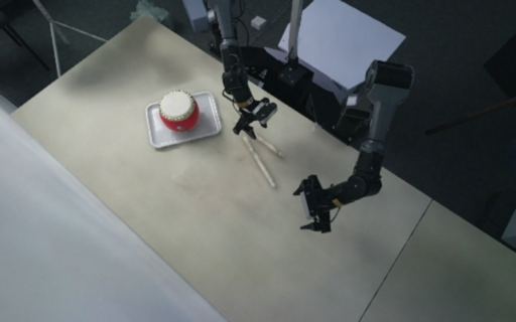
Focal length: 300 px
Prompt: teleop here, will the red drum seen at (183, 119) fit between the pads at 0.083 m open? (yes/no)
Response: No

